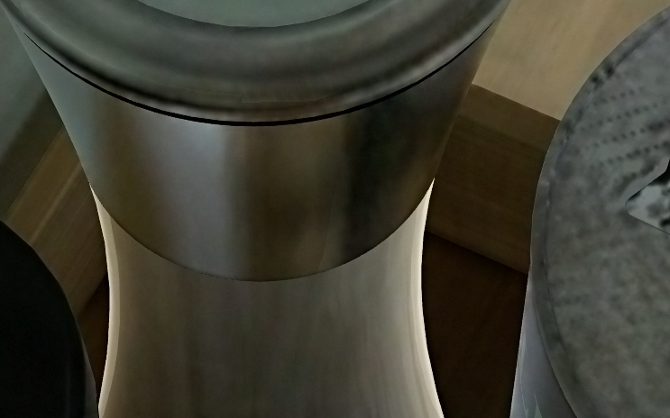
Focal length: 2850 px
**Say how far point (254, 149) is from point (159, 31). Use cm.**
1.8 centimeters

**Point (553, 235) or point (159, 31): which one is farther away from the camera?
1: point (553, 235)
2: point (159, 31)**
1

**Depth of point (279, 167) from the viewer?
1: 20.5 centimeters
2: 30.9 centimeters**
2

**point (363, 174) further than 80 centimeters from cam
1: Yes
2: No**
2

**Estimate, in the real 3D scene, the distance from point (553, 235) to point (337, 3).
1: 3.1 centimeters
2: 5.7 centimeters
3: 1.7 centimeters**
2

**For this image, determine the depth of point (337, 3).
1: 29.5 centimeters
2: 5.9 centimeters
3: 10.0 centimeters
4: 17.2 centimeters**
1

